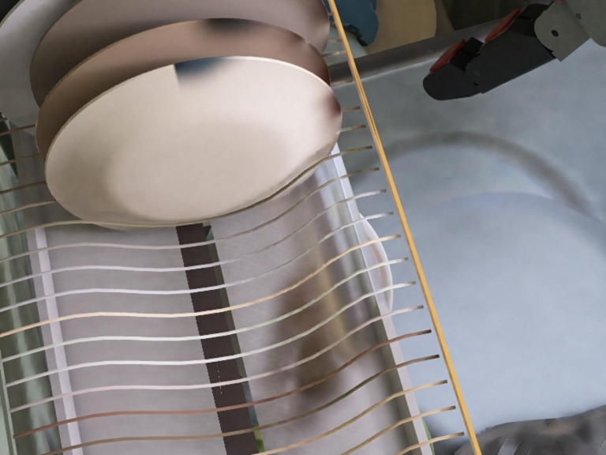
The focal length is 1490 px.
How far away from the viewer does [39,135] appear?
95.7 cm

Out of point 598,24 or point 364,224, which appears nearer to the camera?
point 598,24

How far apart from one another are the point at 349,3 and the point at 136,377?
75.5 cm

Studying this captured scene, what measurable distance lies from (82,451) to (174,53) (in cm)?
26.6

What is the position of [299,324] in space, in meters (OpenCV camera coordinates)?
(-0.002, 0.065, 0.999)

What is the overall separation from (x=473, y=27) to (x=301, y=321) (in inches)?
20.49

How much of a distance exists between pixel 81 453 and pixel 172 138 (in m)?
0.215

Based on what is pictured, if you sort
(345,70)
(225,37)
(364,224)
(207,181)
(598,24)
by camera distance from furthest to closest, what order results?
(345,70) > (364,224) > (598,24) > (207,181) > (225,37)

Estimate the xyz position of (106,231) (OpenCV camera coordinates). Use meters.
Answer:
(-0.138, 0.003, 1.044)

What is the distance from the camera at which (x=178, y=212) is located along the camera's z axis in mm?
1002

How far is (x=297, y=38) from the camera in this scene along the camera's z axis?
36.86 inches

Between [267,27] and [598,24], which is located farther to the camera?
[598,24]

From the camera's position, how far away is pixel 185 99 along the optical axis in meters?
0.906

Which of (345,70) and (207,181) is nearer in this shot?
(207,181)

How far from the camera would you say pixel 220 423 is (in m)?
0.969

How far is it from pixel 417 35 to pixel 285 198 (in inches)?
25.59

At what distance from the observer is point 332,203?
1042 mm

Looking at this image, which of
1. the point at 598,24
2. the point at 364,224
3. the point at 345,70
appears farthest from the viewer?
the point at 345,70

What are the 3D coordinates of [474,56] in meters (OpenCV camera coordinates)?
(0.140, -0.139, 1.210)

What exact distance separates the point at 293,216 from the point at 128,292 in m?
0.138

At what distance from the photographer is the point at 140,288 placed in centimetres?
102.0

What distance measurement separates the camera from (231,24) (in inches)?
35.70

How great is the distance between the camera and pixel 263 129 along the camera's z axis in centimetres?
94.2
